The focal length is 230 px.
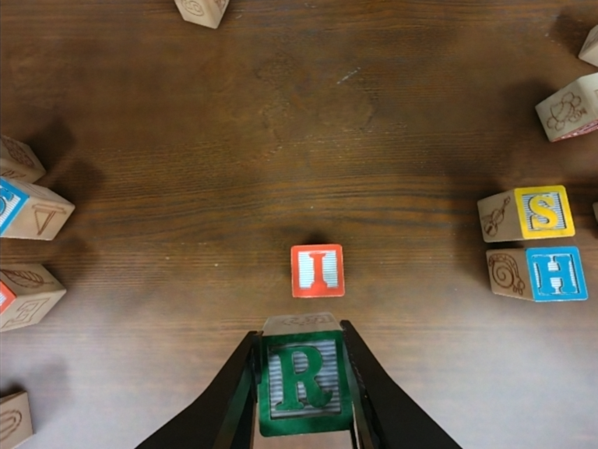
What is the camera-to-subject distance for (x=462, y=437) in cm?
14.7

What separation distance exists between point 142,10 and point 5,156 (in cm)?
15.5

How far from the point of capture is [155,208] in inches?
6.79

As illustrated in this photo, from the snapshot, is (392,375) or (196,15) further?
(196,15)

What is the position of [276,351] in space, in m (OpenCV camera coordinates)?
(-0.008, 0.042, 0.076)

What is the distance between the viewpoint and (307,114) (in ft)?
0.591

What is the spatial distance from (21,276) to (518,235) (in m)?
0.308

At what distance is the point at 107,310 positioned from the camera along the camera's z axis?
0.163 meters

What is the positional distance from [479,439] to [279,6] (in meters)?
0.346

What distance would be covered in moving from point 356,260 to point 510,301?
0.107 metres

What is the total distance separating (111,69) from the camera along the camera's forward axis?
0.621 feet

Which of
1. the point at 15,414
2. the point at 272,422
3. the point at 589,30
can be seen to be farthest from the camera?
the point at 589,30

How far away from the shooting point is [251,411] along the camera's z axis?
7.4 centimetres

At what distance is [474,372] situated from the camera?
0.152 meters

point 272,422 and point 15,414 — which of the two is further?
point 15,414

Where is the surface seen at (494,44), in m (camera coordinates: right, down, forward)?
(0.155, -0.143, 0.185)

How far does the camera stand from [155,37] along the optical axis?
0.632 ft
